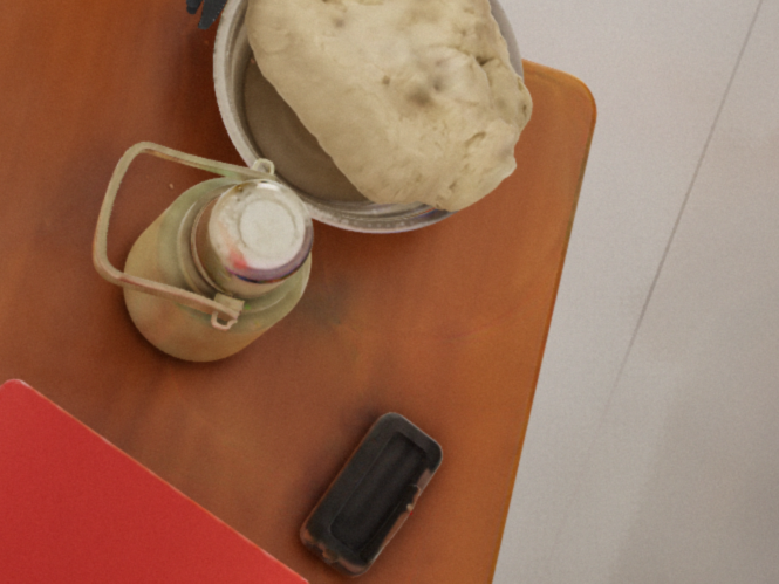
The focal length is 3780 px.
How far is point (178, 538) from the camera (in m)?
2.265
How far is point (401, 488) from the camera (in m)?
2.553
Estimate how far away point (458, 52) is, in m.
2.531
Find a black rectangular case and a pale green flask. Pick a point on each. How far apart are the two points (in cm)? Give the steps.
Black rectangular case: at (354, 540), depth ≈ 253.5 cm
Pale green flask: at (155, 284), depth ≈ 242.2 cm
Gap across the image ≈ 21.9 cm
Depth gap = 253.5 − 242.2 = 11.3 cm
Distance = √(gap across the image² + depth gap²) = √(21.9² + 11.3²) = 24.6 cm
